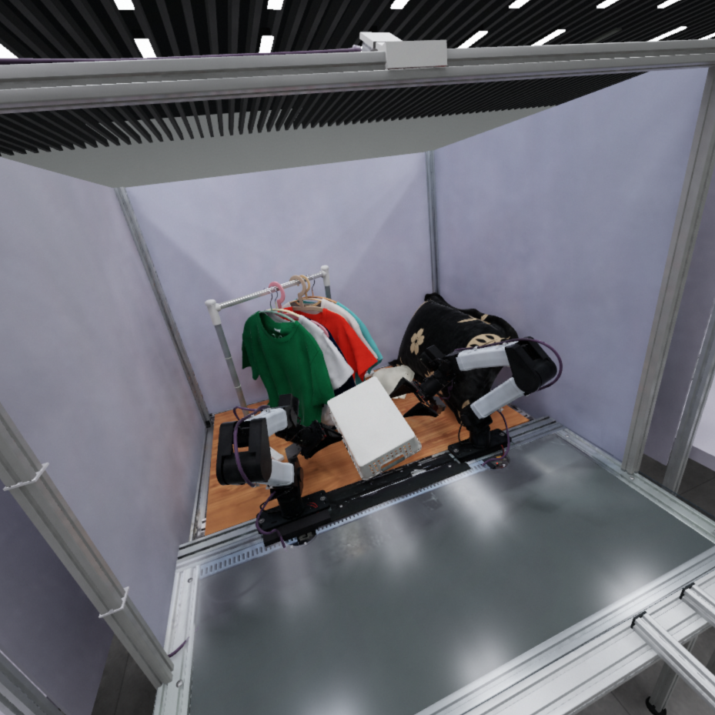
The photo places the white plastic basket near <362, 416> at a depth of 1.11 metres.
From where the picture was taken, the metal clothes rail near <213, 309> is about 1.11 metres away.
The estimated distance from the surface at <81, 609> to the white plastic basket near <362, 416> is 0.79 metres.
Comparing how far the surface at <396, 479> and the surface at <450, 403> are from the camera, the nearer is the surface at <396, 479>.
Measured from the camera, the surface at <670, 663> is 0.56 metres away.
